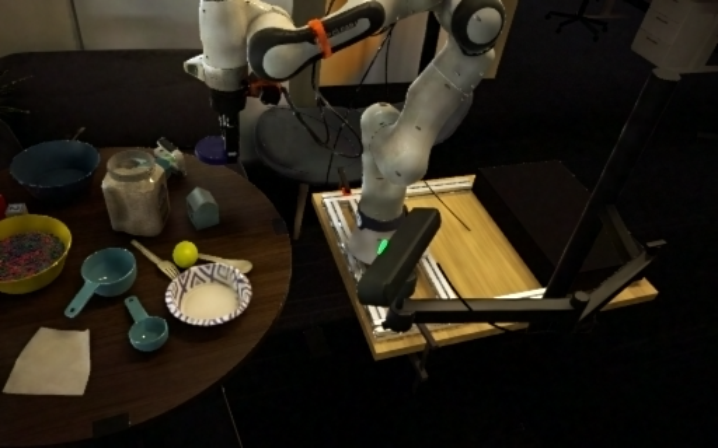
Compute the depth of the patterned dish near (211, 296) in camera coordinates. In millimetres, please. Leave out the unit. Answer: 1027
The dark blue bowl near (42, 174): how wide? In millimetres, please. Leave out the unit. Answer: 173
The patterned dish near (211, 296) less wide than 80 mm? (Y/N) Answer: N
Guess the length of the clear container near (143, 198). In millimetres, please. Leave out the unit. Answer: 172
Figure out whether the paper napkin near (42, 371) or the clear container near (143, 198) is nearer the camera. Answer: paper napkin
